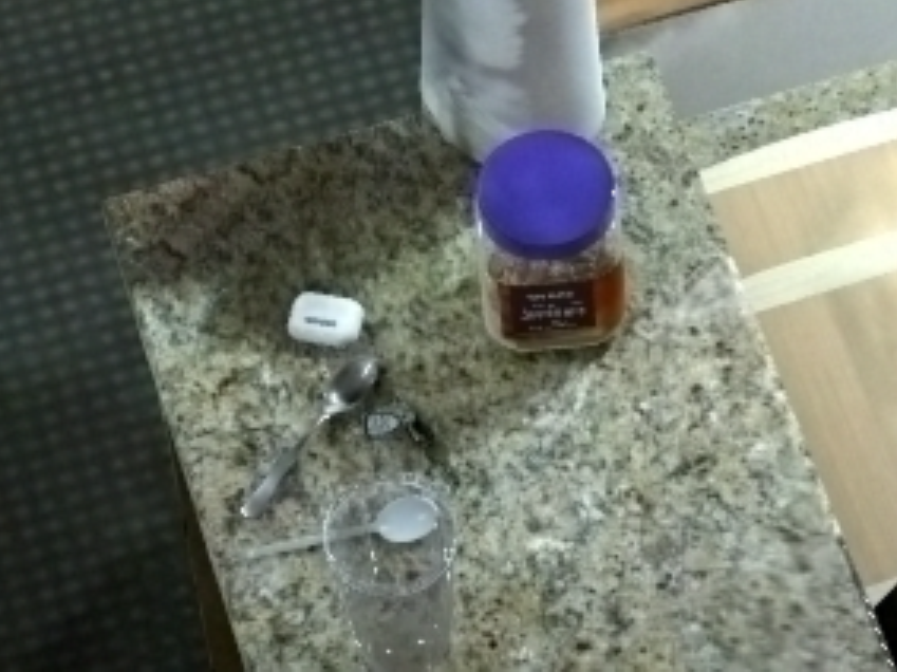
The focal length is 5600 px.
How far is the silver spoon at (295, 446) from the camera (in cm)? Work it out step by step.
Actual size: about 17.3 cm
Edges: (241, 510), (373, 358)
Size in pixels = sqrt((373 - 241)^2 + (510 - 358)^2) = 201 px
Depth = focal length * actual size / size in pixels = 5600 * 17.3 / 201 = 482.0 cm
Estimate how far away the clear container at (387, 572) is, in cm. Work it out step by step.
Actual size: about 9.3 cm
Edges: (332, 572), (452, 572)
Size in pixels = 452 - 332 = 120 px
Depth = focal length * actual size / size in pixels = 5600 * 9.3 / 120 = 434.0 cm
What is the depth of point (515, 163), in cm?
457.9
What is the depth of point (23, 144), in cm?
597.3
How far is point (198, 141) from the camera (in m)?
5.971
